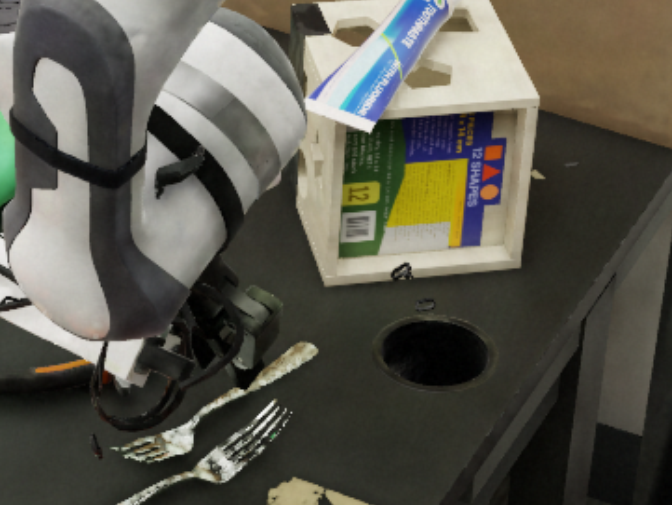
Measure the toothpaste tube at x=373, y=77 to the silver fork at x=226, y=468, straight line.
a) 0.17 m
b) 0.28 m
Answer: b) 0.28 m
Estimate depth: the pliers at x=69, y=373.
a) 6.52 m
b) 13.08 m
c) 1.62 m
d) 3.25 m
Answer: c) 1.62 m
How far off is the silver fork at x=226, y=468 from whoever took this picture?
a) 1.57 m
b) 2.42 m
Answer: a) 1.57 m
